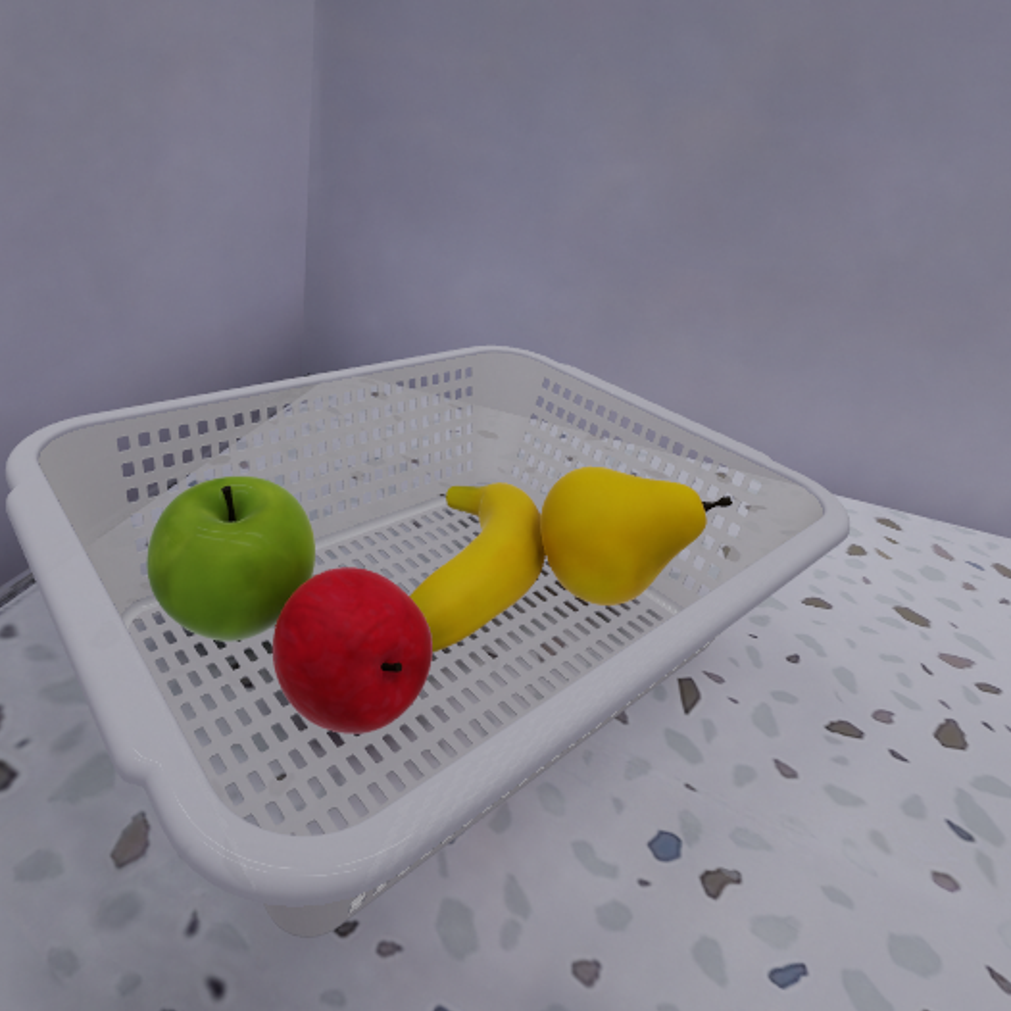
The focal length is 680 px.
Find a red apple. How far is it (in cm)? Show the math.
Pixel: (350, 627)
Endpoints: (293, 594), (408, 708)
Apparent size = sqrt((408 - 293)^2 + (708 - 594)^2) = 162 px
Physical size ≈ 6.9 cm
Depth = focal length * physical size / apparent size = 680 * 6.9 / 162 = 29.0 cm
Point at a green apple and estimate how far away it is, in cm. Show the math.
Pixel: (202, 575)
Endpoints: (177, 622), (281, 486)
Apparent size = sqrt((281 - 177)^2 + (622 - 486)^2) = 171 px
Physical size ≈ 7.8 cm
Depth = focal length * physical size / apparent size = 680 * 7.8 / 171 = 31.0 cm
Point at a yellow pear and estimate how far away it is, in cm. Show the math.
Pixel: (608, 560)
Endpoints: (616, 605), (642, 478)
Apparent size = sqrt((642 - 616)^2 + (605 - 478)^2) = 130 px
Physical size ≈ 7.3 cm
Depth = focal length * physical size / apparent size = 680 * 7.3 / 130 = 38.2 cm
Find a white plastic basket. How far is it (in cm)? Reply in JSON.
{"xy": [81, 510], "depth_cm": 33.0}
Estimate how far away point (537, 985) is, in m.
0.23
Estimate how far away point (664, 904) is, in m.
0.26
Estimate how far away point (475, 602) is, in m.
0.35
